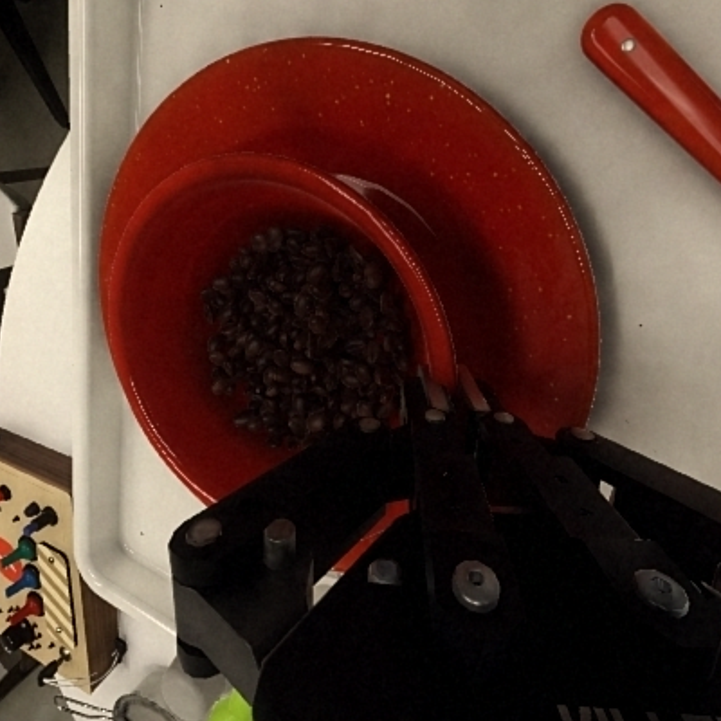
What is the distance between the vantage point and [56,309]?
0.31m

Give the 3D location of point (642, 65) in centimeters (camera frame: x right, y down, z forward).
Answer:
(9.5, -10.1, 13.3)

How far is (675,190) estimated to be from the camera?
0.15 metres

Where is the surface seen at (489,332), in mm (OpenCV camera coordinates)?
(56, -16, 190)

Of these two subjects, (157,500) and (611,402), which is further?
(157,500)

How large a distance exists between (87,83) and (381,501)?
0.792 ft

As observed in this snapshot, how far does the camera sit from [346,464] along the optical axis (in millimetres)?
104

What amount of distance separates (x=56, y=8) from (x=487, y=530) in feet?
5.31

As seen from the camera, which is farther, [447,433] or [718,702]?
[447,433]

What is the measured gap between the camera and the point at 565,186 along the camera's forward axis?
164 millimetres

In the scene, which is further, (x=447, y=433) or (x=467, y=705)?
(x=447, y=433)

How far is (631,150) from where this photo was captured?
15.2cm

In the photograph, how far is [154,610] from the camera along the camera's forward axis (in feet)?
1.08

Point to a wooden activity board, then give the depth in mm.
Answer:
(20, 525), 363 mm

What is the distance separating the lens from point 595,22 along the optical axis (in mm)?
133

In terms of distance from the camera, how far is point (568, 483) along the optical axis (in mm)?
92

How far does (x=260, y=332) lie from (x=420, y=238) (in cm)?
9.6

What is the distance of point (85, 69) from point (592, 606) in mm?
281

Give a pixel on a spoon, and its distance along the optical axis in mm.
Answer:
(680,94), 133 mm
